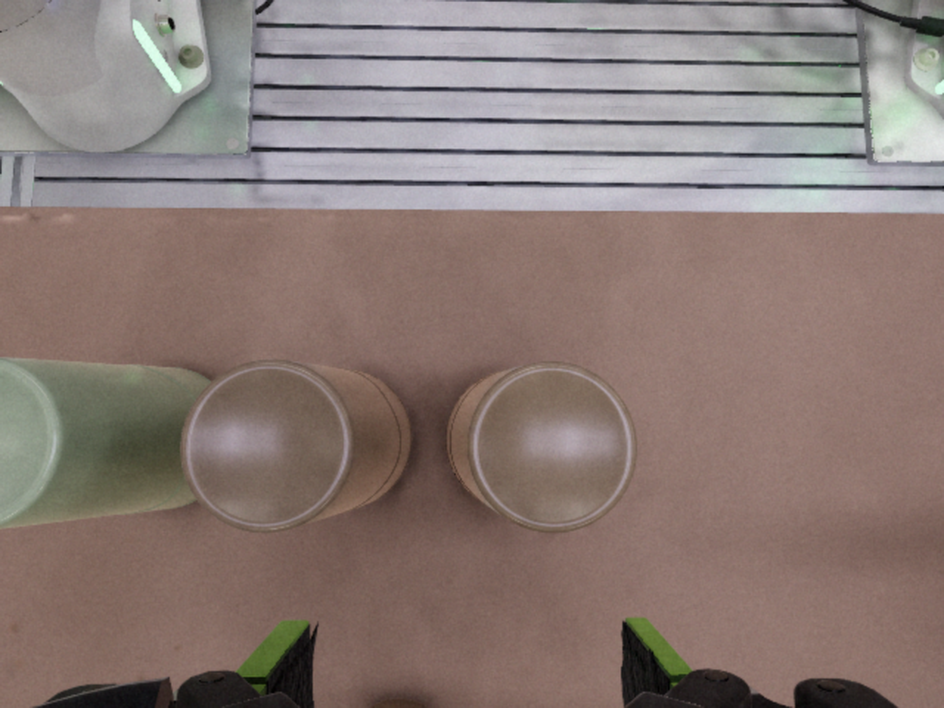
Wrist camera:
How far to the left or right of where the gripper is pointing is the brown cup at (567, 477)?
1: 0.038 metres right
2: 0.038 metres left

1

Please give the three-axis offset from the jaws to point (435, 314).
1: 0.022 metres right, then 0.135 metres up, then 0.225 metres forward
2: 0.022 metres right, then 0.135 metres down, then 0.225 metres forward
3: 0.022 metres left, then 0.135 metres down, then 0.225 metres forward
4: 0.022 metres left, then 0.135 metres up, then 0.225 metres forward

4

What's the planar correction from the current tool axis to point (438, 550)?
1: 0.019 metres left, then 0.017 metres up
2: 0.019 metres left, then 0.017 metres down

2

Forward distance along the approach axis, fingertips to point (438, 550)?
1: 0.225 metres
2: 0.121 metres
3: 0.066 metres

1

